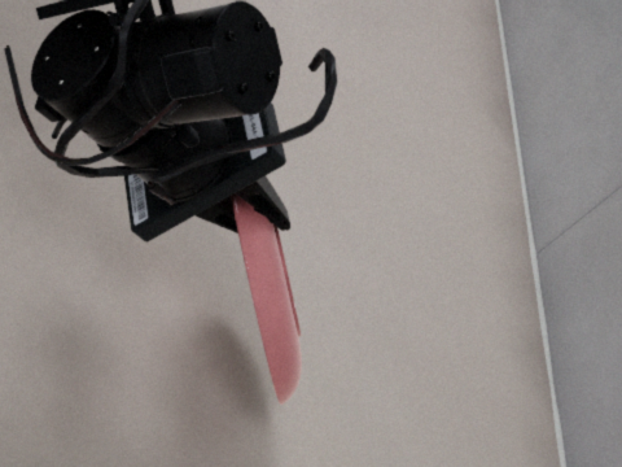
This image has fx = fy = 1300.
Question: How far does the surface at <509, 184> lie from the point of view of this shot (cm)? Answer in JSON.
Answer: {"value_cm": 141}

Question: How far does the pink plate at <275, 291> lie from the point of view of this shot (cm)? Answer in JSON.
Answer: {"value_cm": 80}

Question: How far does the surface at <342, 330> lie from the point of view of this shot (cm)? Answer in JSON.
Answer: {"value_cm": 106}

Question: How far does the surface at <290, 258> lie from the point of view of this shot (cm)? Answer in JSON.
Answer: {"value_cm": 107}

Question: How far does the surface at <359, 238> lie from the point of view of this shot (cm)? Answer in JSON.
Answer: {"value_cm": 116}

